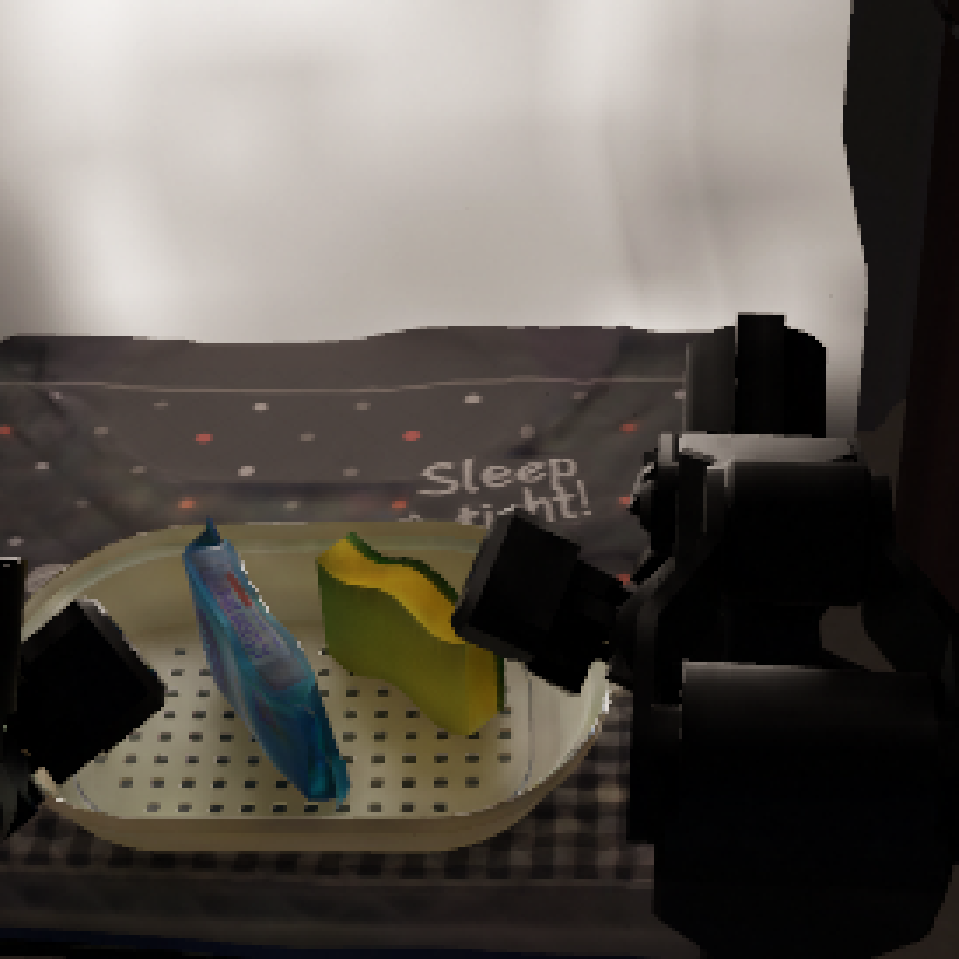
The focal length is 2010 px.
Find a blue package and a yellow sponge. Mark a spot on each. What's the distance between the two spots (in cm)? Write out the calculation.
Blue package: pixel (299, 740), depth ≈ 97.3 cm
Yellow sponge: pixel (407, 628), depth ≈ 100.2 cm
Offset in the image plane ≈ 7.5 cm
Depth offset = 100.2 - 97.3 = 2.9 cm
Straight-line distance = √(offset in the image plane² + depth offset²) = √(7.5² + 2.9²) = 8.0 cm
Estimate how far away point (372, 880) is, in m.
0.965
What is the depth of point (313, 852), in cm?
98.0
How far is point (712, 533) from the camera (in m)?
0.533
